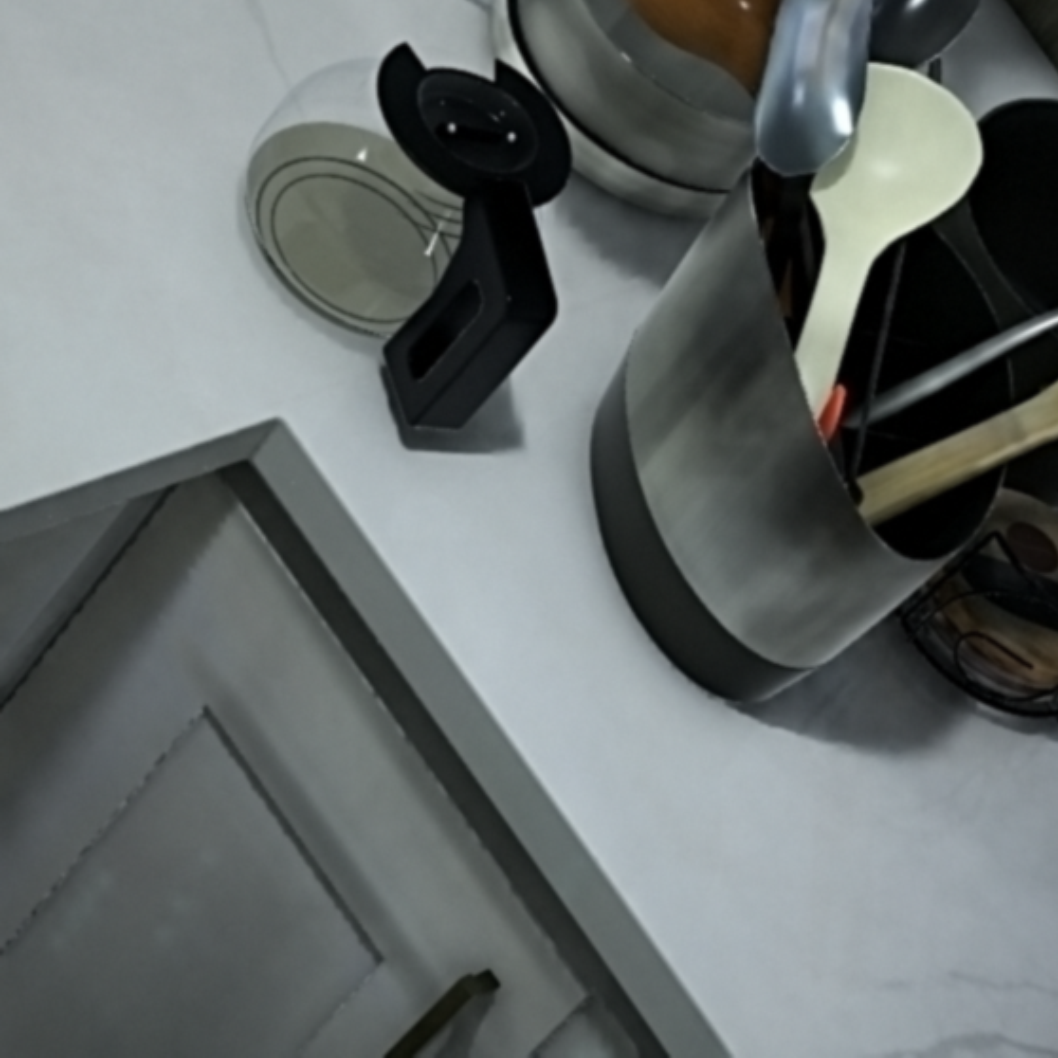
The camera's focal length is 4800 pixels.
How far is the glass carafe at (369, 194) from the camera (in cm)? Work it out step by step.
Actual size ≈ 15.6 cm
Edges: (283, 98), (519, 363)
Apparent size = √((519 - 283)² + (363 - 98)²) = 355 px
Distance = focal length × actual size / apparent size = 4800 × 15.6 / 355 = 210.9 cm
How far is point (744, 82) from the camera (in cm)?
198.8
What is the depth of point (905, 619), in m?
2.10
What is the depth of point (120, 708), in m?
2.11
